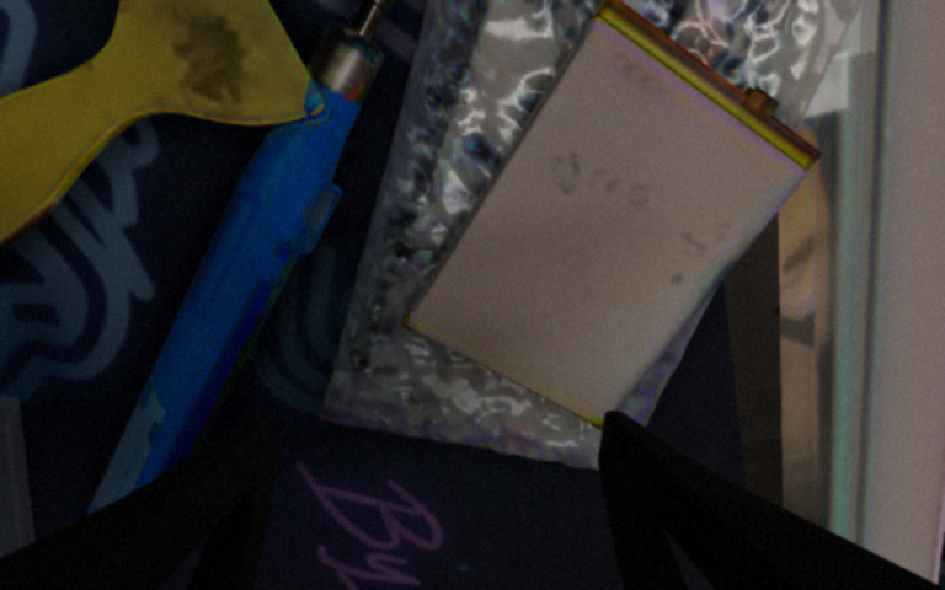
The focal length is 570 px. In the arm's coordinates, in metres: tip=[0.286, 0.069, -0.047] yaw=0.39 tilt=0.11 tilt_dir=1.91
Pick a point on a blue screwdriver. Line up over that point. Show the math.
Blue screwdriver: at (185, 400)
Going straight down, the gripper lands at: (440, 348)
Error right in the picture ≈ -0.064 m
Error up in the picture ≈ -0.007 m
Picture right, in the arm's axes = (cos(yaw), sin(yaw)) = (cos(0.39), sin(0.39)) = (0.925, 0.380)
Picture up, in the arm's axes = (-sin(yaw), cos(yaw)) = (-0.380, 0.925)
Move = error right · picture right + error up · picture up = -0.064 · (0.925, 0.380) + (-0.007) · (-0.380, 0.925) = (-0.057, -0.031) m
New position = tip + move = (0.286, 0.069) + (-0.057, -0.031) = (0.229, 0.038) m
Length of the move = √((-0.057)² + (-0.031)²) = 0.065 m
Lined up before moving (within 0.02 m)? 0.065 ≥ 0.02, so no
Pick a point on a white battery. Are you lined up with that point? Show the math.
White battery: at (572, 225)
Going straight down, the gripper lands at: (440, 348)
Error right in the picture ≈ 0.033 m
Error up in the picture ≈ 0.035 m
Picture right, in the arm's axes = (cos(yaw), sin(yaw)) = (cos(0.39), sin(0.39)) = (0.925, 0.380)
Picture up, in the arm's axes = (-sin(yaw), cos(yaw)) = (-0.380, 0.925)
Move = error right · picture right + error up · picture up = 0.033 · (0.925, 0.380) + 0.035 · (-0.380, 0.925) = (0.017, 0.045) m
New position = tip + move = (0.286, 0.069) + (0.017, 0.045) = (0.303, 0.114) m
Length of the move = √(0.017² + 0.045²) = 0.048 m
Lined up (within 0.02 m)? 0.048 ≥ 0.02, so no
